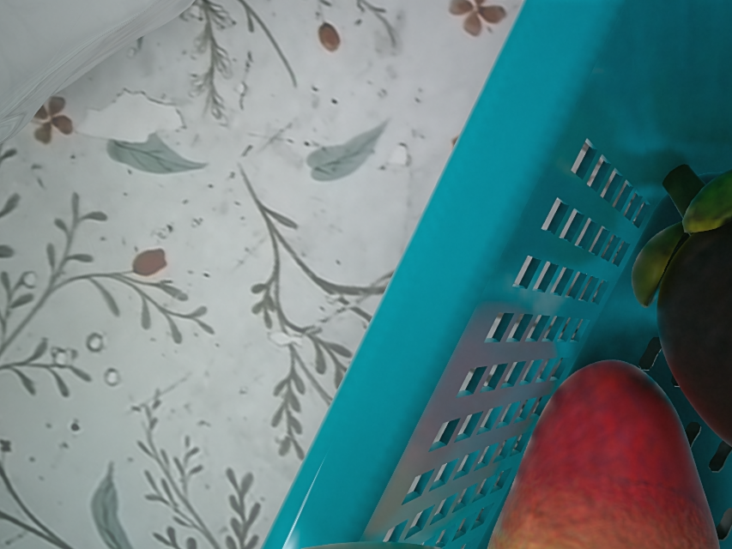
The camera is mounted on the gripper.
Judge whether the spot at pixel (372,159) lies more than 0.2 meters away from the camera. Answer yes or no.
yes

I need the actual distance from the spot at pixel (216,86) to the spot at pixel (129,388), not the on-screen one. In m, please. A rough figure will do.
roughly 0.09 meters

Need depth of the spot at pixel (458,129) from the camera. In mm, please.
roughly 237 millimeters

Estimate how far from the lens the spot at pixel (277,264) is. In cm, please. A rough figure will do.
roughly 25 centimeters

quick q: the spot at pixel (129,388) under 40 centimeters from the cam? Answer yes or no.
yes

